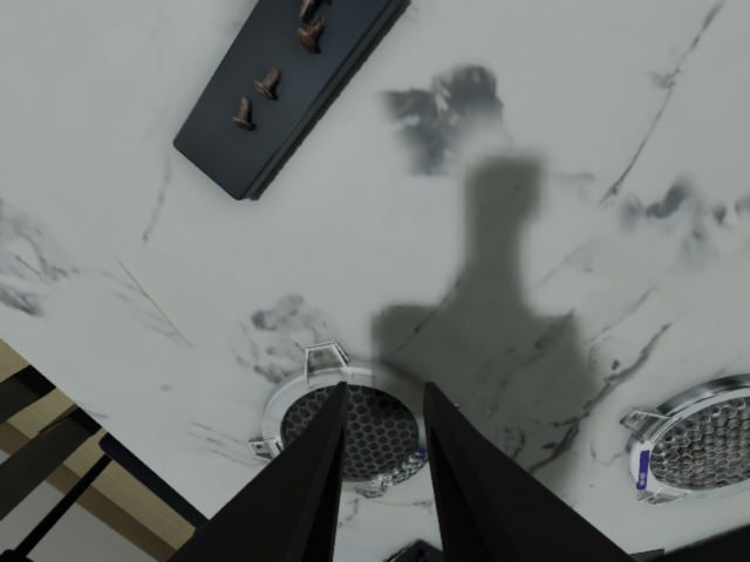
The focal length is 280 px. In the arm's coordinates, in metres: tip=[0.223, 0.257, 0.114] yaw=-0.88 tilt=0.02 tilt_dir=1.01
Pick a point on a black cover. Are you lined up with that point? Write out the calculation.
Black cover: at (343, 43)
Where the gripper would land: (383, 323)
Gap right in the picture ~ -0.016 m
Gap up in the picture ~ 0.119 m
Picture right, in the arm's axes = (cos(yaw), sin(yaw)) = (cos(-0.88), sin(-0.88)) = (0.637, -0.771)
Picture up, in the arm's axes = (-sin(yaw), cos(yaw)) = (0.771, 0.637)
Move = gap right * picture right + gap up * picture up = -0.016 * (0.637, -0.771) + 0.119 * (0.771, 0.637) = (0.082, 0.088) m
Goal = tip + move = (0.223, 0.257) + (0.082, 0.088) = (0.305, 0.345) m
Length of the move = sqrt(0.082**2 + 0.088**2) = 0.120 m
Lined up (within 0.02 m)? 0.120 >= 0.02, so no
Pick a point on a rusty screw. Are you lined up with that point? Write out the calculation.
Rusty screw: at (320, 21)
Where the gripper would land: (383, 323)
Gap right in the picture ~ -0.023 m
Gap up in the picture ~ 0.125 m
Picture right, in the arm's axes = (cos(yaw), sin(yaw)) = (cos(-0.88), sin(-0.88)) = (0.637, -0.771)
Picture up, in the arm's axes = (-sin(yaw), cos(yaw)) = (0.771, 0.637)
Move = gap right * picture right + gap up * picture up = -0.023 * (0.637, -0.771) + 0.125 * (0.771, 0.637) = (0.082, 0.097) m
Goal = tip + move = (0.223, 0.257) + (0.082, 0.097) = (0.305, 0.354) m
Length of the move = sqrt(0.082**2 + 0.097**2) = 0.127 m
Lined up (within 0.02 m)? 0.127 >= 0.02, so no
